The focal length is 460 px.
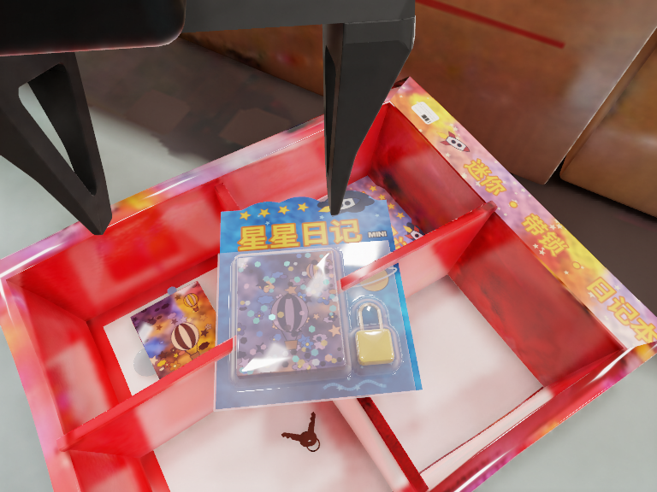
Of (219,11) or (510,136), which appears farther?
(510,136)

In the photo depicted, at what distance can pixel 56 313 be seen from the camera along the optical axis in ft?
0.946

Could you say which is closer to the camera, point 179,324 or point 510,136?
point 179,324

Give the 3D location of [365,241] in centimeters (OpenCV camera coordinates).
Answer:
(2.2, -0.3, 26.4)

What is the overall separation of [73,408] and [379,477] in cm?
18.0

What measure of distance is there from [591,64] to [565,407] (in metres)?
0.221

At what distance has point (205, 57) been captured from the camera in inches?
18.98

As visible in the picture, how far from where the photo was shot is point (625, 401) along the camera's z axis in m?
0.311

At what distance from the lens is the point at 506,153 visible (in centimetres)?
39.3

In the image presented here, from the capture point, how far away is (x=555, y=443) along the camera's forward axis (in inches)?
11.71

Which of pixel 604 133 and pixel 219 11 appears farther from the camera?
pixel 604 133

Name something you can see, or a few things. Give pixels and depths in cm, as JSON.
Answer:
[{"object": "dark reddish-brown keys", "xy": [304, 439], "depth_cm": 29.1}]

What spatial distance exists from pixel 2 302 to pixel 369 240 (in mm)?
203

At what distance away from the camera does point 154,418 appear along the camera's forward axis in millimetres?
244

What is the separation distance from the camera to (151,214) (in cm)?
27.8

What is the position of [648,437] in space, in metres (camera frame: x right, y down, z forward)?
(0.210, 0.126, 0.300)

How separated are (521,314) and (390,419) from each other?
10.9cm

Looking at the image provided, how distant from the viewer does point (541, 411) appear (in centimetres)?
21.9
